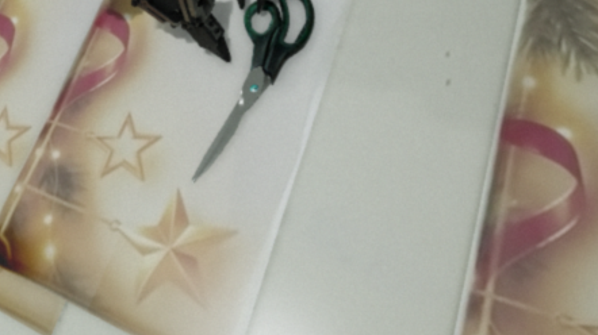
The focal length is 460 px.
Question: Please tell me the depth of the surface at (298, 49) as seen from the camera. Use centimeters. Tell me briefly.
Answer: Looks like 49.1 centimeters.

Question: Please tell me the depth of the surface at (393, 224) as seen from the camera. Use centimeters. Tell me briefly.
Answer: Looks like 46.1 centimeters.

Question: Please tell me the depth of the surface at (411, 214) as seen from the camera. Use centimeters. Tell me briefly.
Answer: Looks like 46.4 centimeters.

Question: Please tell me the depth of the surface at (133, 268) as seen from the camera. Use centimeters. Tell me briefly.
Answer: Looks like 44.0 centimeters.

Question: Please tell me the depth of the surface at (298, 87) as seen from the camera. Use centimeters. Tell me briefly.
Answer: Looks like 49.0 centimeters.

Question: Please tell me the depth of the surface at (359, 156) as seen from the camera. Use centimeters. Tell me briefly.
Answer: Looks like 47.6 centimeters.

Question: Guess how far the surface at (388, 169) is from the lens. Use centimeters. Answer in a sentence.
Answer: Its depth is about 47.3 centimeters.

